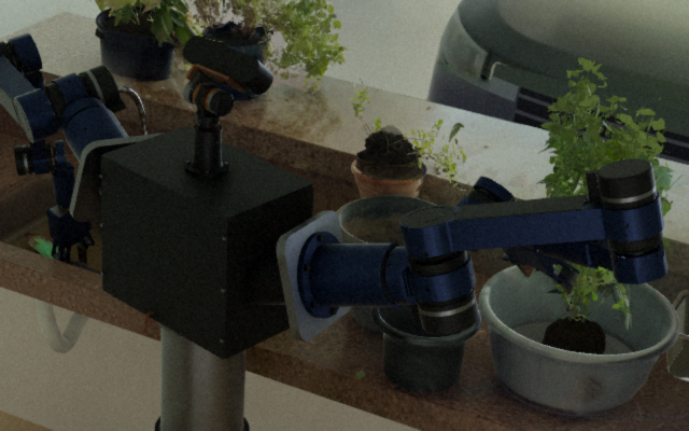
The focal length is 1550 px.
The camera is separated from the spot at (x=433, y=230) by 214cm.
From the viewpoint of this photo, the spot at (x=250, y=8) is 360cm away.
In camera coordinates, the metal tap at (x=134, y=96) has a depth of 355cm.
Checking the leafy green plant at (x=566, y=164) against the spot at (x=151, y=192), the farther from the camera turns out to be the leafy green plant at (x=566, y=164).
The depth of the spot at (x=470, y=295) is 219cm.
